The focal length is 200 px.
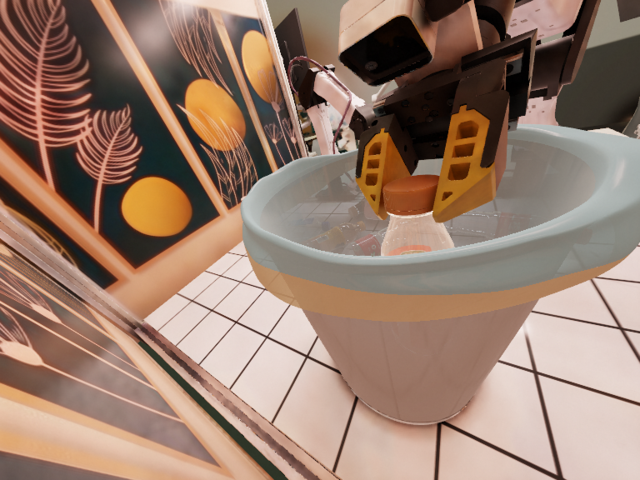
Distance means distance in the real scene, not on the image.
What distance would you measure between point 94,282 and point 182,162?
1.356 ft

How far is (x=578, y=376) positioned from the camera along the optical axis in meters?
0.24

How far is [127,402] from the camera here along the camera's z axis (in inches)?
6.08

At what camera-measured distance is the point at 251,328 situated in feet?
1.41

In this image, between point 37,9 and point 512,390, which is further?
point 37,9

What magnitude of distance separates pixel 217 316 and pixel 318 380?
305mm

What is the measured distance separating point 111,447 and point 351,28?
24.0 cm

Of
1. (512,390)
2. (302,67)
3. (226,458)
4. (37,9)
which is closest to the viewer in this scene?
(226,458)

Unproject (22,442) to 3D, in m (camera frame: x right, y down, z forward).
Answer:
(-0.099, 0.068, 0.066)

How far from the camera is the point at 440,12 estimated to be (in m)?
0.10

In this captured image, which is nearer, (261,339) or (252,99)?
(261,339)

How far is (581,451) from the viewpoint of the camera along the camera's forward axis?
20.0 cm

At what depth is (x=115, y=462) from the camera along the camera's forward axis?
89 millimetres

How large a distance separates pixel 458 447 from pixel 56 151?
0.89 meters

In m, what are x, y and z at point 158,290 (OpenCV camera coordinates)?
(-0.510, 0.160, 0.629)

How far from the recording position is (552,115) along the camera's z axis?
0.40 m

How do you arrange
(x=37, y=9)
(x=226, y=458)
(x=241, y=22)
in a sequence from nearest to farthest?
(x=226, y=458), (x=37, y=9), (x=241, y=22)

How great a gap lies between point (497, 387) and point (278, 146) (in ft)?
3.58

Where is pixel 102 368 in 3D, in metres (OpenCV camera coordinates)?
(-0.197, 0.116, 0.180)

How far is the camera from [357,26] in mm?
101

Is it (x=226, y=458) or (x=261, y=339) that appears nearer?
(x=226, y=458)

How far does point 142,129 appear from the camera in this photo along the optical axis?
22.31 inches

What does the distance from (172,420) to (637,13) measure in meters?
1.61
